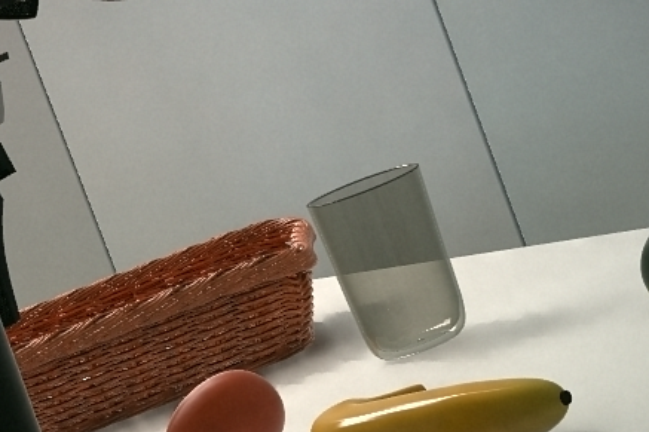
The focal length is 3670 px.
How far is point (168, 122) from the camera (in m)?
2.693
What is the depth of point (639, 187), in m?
2.406
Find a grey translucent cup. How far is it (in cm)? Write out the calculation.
Position in the image: (351, 224)
Endpoints: (340, 285), (445, 243)
Span in pixels = √((445 − 340)² + (285 − 243)²) = 113 px
Actual span ≈ 6.4 cm
Distance from the camera = focal length × actual span ÷ span in pixels = 3670 × 6.4 ÷ 113 = 207.9 cm
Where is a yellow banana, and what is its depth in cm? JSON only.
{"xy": [434, 431], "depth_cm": 168.7}
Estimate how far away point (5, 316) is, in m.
2.010
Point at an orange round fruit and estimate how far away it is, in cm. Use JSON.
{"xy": [205, 428], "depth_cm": 184.4}
